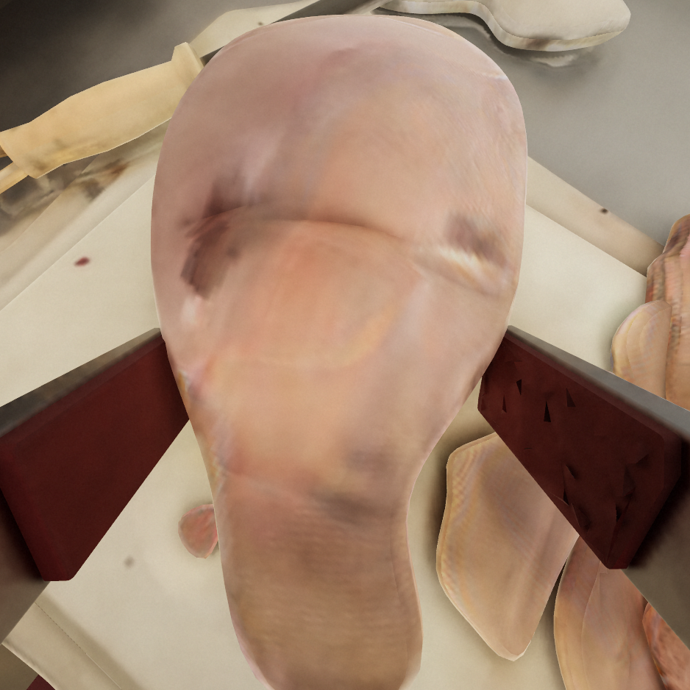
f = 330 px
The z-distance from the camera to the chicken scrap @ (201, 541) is 13 centimeters.
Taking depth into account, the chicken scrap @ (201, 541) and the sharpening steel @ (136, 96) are 21 centimeters apart.
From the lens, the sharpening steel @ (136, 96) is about 17 centimeters away.
